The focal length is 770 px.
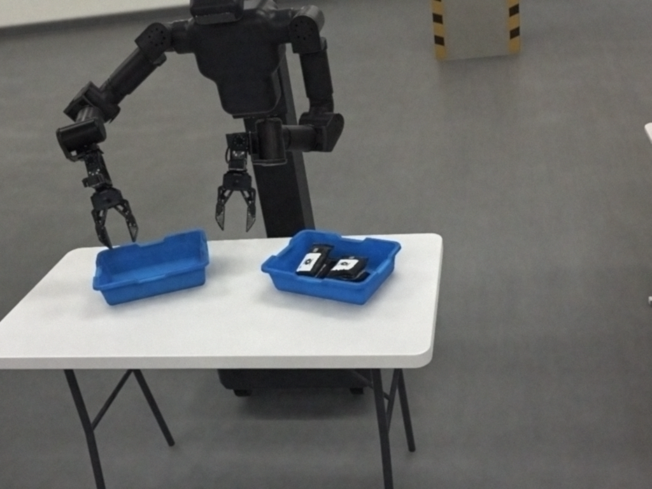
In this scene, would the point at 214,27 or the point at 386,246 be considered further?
the point at 214,27

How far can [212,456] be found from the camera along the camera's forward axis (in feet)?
8.729

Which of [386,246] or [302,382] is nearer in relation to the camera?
[386,246]

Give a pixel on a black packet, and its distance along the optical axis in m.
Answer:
[318,261], 2.030 m

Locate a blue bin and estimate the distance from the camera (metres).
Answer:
[141, 281], 2.074 metres

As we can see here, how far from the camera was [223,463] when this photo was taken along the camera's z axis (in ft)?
8.602

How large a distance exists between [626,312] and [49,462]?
2.269 meters

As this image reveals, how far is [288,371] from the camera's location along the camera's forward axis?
8.954 feet

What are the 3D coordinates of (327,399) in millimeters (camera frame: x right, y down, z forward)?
(6, 575, 2847)

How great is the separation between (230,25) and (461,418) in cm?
150.4

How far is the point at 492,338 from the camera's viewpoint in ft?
9.958

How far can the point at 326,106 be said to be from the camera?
2.345 metres

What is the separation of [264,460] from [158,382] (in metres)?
0.700

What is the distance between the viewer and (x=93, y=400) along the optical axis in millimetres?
3055

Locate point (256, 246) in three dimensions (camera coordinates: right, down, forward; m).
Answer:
(-0.209, 0.005, 2.322)

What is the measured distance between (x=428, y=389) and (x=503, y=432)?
0.349 m

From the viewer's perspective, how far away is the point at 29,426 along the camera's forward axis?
296.4cm

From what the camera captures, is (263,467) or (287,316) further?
(263,467)

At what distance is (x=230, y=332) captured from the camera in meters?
1.918
